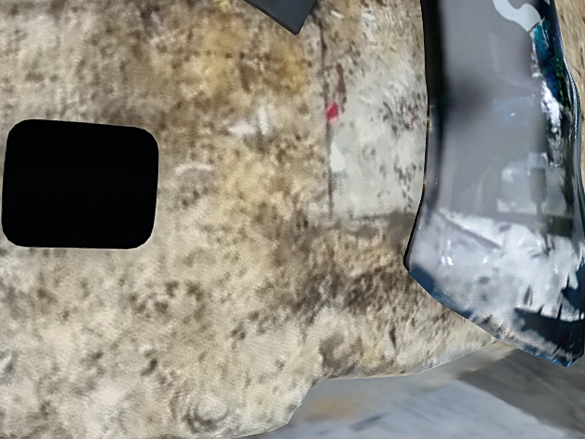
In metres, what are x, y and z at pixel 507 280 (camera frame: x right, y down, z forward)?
(0.119, 0.031, 0.233)

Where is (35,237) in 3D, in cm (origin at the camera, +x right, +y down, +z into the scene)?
(-8.8, 0.5, 14.0)

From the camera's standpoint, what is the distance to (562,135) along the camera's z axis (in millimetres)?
226

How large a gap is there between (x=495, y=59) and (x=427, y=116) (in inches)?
2.02

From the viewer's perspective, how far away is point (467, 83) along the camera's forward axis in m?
0.23

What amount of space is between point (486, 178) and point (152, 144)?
172 millimetres

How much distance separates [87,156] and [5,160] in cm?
2.9

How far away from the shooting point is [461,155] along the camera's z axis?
236 millimetres

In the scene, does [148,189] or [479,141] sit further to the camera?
[479,141]

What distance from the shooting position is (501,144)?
23.0 centimetres

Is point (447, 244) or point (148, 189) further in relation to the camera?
point (447, 244)

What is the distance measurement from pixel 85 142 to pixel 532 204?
221mm

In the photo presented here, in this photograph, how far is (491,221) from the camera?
233 millimetres

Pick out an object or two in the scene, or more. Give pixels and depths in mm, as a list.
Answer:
- curved camouflage shell (485, 17): 223 mm

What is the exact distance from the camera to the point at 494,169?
232 millimetres

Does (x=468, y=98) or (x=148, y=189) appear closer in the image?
(x=148, y=189)

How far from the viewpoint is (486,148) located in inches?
9.14

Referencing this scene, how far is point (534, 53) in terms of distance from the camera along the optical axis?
22.1cm
